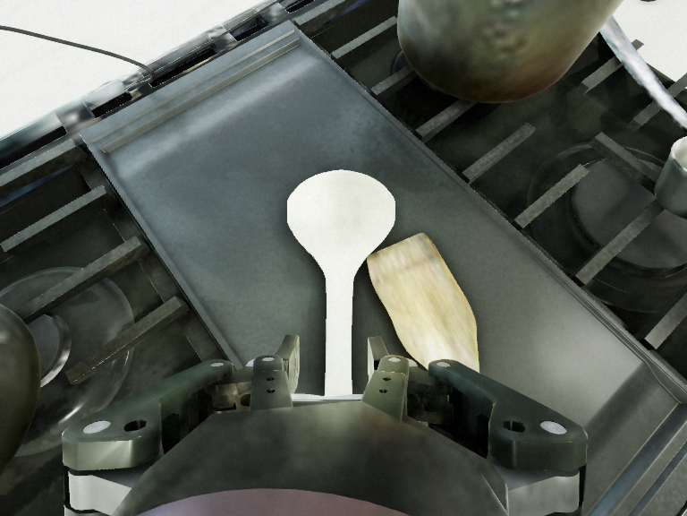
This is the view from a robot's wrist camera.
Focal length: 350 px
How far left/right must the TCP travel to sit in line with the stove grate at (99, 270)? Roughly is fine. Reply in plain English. Centering the tool tip on the stove grate at (99, 270) calls for a sideways translation of 18 cm left.
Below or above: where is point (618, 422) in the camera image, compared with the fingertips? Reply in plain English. In the camera image, point (618, 422) is below the fingertips.
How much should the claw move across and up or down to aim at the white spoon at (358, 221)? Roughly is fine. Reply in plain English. The alignment correction needed for the white spoon in the tool frame is 2 cm right and 7 cm up.
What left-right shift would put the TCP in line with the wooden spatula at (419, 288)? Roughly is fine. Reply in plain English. The lateral shift required before the jaws line up with the wooden spatula is 6 cm right.
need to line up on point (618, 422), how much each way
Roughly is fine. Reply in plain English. Relative to where the gripper currently aims, point (618, 422) lies 19 cm right and 6 cm down.
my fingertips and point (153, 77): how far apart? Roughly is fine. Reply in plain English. From the fingertips, the distance to point (153, 77) comes to 30 cm.
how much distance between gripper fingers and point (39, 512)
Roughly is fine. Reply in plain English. The separation between the fingertips and point (39, 512) measures 26 cm.
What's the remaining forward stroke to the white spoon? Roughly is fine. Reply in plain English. Ignoring sideways offset, the white spoon is ahead of the fingertips along the gripper's pointing direction by 9 cm.
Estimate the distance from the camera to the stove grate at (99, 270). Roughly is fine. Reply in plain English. The estimated depth of the stove grate at (99, 270) from the camera is 26 cm.
